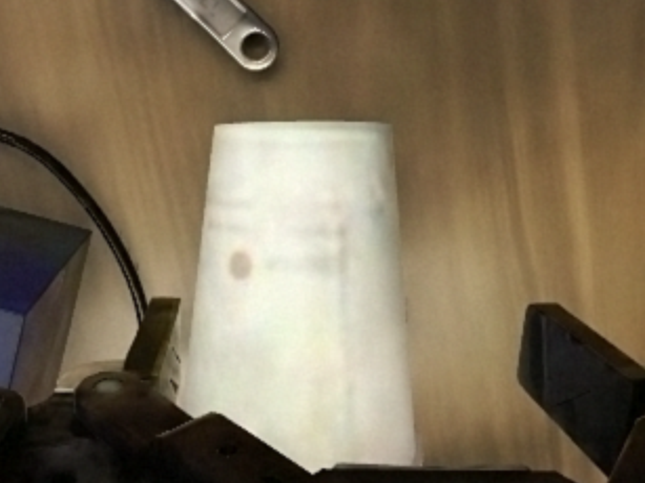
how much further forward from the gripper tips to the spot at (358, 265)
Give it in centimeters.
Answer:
2.0
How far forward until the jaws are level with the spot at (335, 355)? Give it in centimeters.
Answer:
1.0
